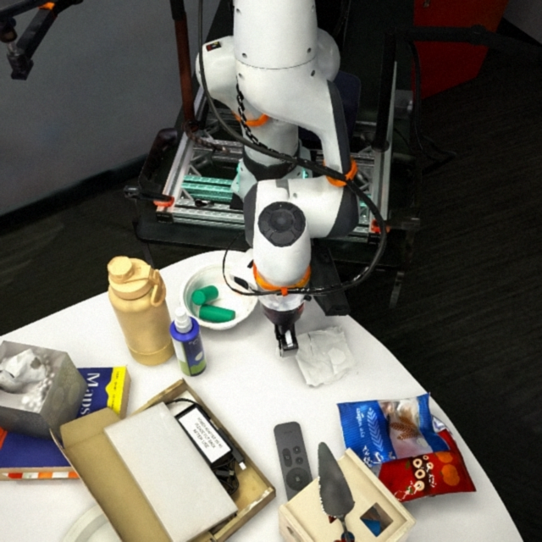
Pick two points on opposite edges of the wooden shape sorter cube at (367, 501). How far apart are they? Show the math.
Actual size ≈ 7.7 cm
Edge pixels: (345, 522), (385, 486)
Apparent size = sqrt((385 - 345)^2 + (522 - 486)^2) = 54 px
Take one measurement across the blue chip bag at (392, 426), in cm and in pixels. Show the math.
Actual size ≈ 9.7 cm
Edge pixels: (386, 399), (399, 458)
Apparent size = sqrt((399 - 386)^2 + (458 - 399)^2) = 60 px
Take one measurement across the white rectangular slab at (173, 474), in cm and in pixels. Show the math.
Actual size ≈ 23.3 cm
Edge pixels: (136, 413), (207, 530)
Apparent size = sqrt((207 - 136)^2 + (530 - 413)^2) = 137 px
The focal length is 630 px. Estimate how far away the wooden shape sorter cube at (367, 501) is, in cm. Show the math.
Distance from the camera = focal length * actual size / apparent size = 630 * 7.7 / 54 = 89.8 cm
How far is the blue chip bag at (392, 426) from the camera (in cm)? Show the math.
Distance from the camera = focal length * actual size / apparent size = 630 * 9.7 / 60 = 101.8 cm
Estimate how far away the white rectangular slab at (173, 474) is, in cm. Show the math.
Distance from the camera = focal length * actual size / apparent size = 630 * 23.3 / 137 = 107.1 cm
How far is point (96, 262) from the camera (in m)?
2.328
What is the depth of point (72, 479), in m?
1.070
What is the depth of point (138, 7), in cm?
207.2
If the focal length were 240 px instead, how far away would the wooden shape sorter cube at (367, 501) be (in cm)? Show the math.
Distance from the camera = focal length * actual size / apparent size = 240 * 7.7 / 54 = 34.2 cm
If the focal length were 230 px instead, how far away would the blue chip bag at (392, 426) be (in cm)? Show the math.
Distance from the camera = focal length * actual size / apparent size = 230 * 9.7 / 60 = 37.2 cm
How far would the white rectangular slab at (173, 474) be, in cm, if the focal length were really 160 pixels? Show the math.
Distance from the camera = focal length * actual size / apparent size = 160 * 23.3 / 137 = 27.2 cm
